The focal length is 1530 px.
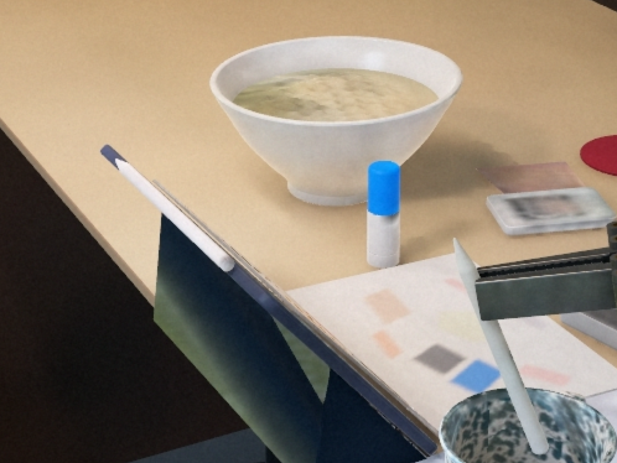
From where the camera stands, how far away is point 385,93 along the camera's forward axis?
1.282 meters

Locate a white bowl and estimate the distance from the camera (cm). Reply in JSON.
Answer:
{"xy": [357, 120], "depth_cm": 122.6}

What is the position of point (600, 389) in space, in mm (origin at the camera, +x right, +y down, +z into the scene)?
(190, 103, 1002)

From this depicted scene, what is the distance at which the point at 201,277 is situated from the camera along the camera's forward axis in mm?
1018

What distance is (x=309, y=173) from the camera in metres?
1.228

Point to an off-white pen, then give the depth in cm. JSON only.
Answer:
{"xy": [535, 432], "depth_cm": 80.2}

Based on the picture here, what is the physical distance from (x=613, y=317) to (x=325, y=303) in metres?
0.204

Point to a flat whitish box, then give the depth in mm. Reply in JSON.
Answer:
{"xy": [561, 203], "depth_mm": 1246}

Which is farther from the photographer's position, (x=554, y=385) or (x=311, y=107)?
(x=311, y=107)

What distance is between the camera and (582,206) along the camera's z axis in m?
1.242

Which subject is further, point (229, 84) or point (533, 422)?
point (229, 84)

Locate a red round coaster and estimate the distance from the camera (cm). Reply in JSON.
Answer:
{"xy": [603, 155], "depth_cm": 134.8}

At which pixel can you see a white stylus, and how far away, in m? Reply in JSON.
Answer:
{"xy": [179, 219], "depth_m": 0.906}

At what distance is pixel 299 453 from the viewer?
915 mm

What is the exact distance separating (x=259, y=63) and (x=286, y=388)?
1.545 feet

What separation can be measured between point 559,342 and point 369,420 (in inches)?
8.28

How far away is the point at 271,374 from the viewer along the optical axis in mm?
937

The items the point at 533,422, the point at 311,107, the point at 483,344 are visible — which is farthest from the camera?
the point at 311,107

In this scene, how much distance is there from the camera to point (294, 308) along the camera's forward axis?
34.28 inches

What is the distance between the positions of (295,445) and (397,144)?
35.8 cm

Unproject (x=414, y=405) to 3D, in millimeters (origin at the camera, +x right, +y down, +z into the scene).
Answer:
(68, 112, 983)

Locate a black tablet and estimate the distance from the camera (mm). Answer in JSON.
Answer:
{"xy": [202, 313], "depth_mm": 1021}

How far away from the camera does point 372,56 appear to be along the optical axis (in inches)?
52.92
